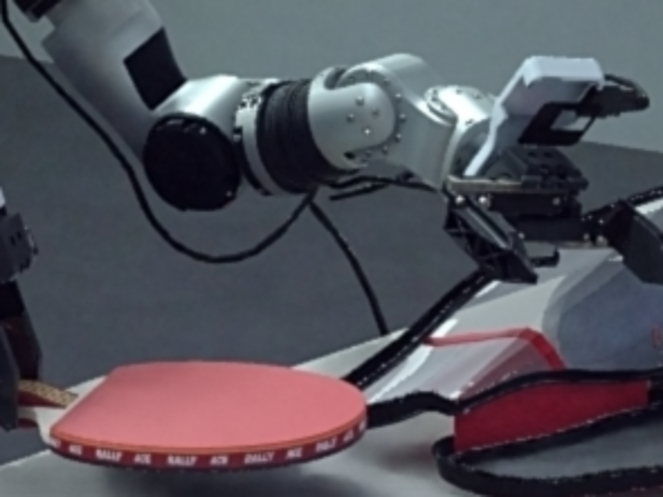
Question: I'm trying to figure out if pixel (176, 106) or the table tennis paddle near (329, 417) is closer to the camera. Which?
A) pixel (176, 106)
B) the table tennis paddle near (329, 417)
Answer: B

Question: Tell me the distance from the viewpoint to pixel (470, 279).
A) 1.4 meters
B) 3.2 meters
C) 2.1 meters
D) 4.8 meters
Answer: C

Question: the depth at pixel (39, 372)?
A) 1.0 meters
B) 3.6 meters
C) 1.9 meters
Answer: C

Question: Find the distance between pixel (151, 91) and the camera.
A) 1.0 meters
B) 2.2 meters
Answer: B

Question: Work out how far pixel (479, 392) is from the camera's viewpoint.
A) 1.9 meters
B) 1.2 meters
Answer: A

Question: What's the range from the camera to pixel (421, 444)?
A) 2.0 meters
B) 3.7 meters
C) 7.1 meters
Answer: A

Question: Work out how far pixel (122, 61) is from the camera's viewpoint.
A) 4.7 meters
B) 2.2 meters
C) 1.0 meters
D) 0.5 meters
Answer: B

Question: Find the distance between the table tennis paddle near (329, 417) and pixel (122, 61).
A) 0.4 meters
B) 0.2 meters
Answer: A

